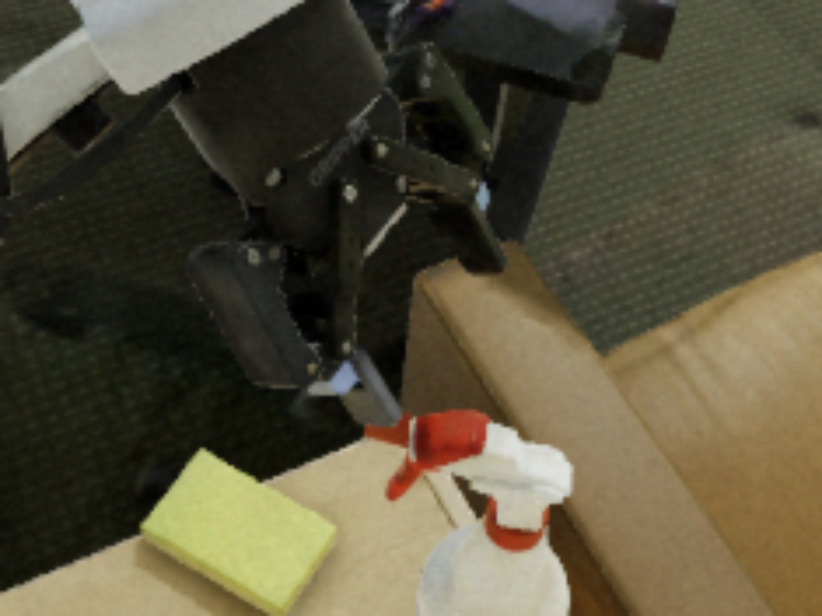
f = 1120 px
The distance between the lens and the yellow sponge near <292, 544> is 0.760 m.
The length of the yellow sponge near <292, 544> is about 0.118 m.
Measured across, the yellow sponge near <292, 544> comes to 0.072 m.
